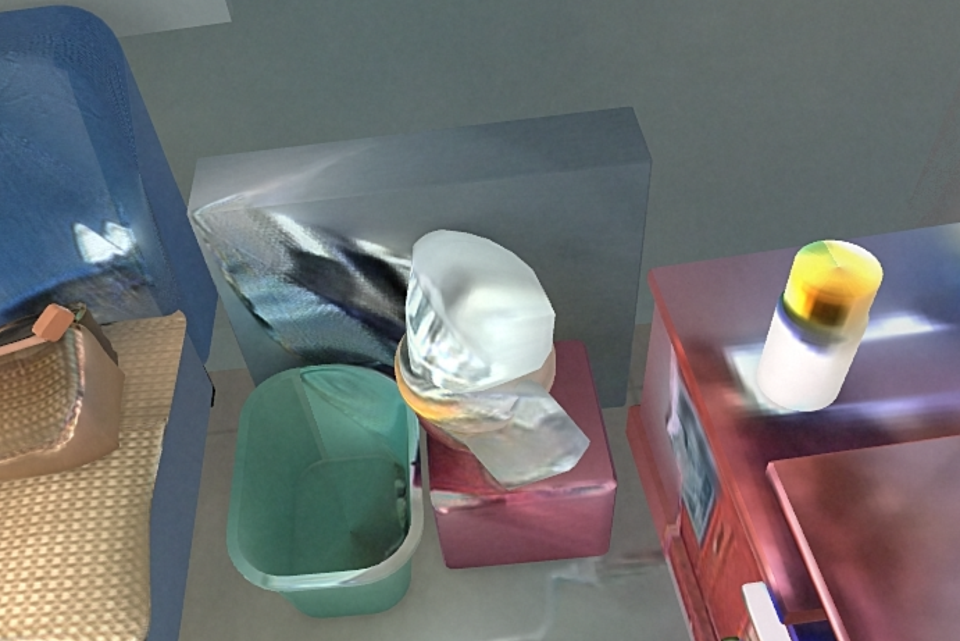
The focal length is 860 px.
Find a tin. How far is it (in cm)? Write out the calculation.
Location: (809, 363)
Endpoints: (784, 407), (850, 243)
Span in pixels = √((850 − 784)² + (407 − 243)²) = 177 px
True span ≈ 20.4 cm
Depth = focal length × true span ÷ span in pixels = 860 × 20.4 ÷ 177 = 99.1 cm
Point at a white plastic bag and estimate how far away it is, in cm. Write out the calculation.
Location: (477, 301)
Endpoints: (470, 391), (489, 239)
Span in pixels = √((489 − 470)² + (391 − 239)²) = 153 px
True span ≈ 20.9 cm
Depth = focal length × true span ÷ span in pixels = 860 × 20.9 ÷ 153 = 117.5 cm
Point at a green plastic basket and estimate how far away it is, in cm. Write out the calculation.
Location: (341, 515)
Endpoints: (325, 364), (325, 617)
Span in pixels = 617 − 364 = 253 px
True span ≈ 39.0 cm
Depth = focal length × true span ÷ span in pixels = 860 × 39.0 ÷ 253 = 132.6 cm
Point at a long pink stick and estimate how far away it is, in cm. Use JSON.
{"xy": [52, 324], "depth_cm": 105.8}
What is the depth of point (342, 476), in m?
1.497
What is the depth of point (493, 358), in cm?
108.4
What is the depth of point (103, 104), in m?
1.063
